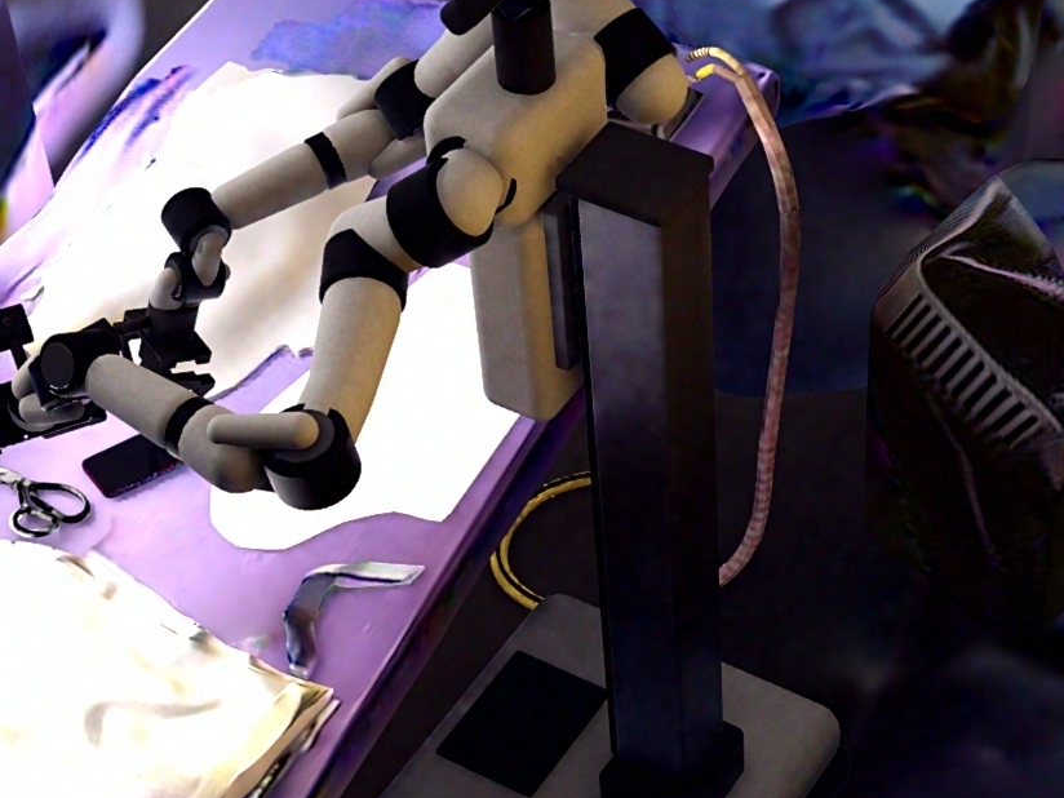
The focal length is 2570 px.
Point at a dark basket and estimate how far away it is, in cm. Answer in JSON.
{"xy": [1040, 360], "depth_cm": 347.5}
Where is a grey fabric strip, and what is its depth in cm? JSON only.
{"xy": [296, 637], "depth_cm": 279.7}
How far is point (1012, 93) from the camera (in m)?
3.88
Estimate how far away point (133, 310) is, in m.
2.96
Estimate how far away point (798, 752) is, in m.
3.36
